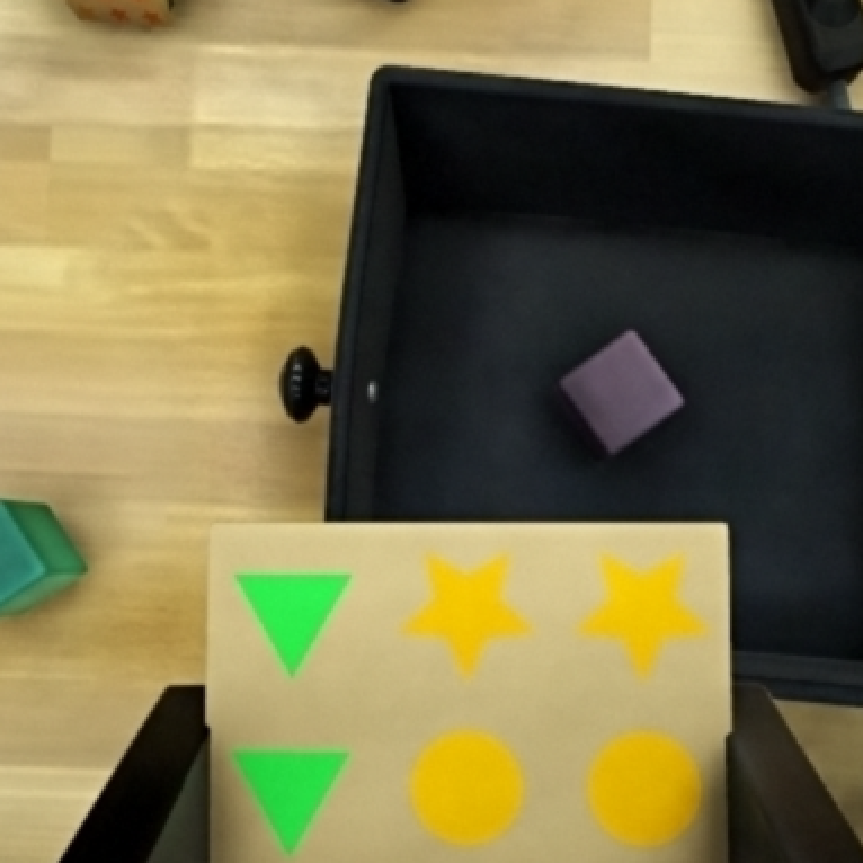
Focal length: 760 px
gap fingertips the lamp cord switch:
242 millimetres
wrist-cam fingertip alignment to the purple cube at (616, 417):
40 millimetres to the right, 7 millimetres up
the purple cube at (616, 417) axial distance ahead of gripper:
121 millimetres
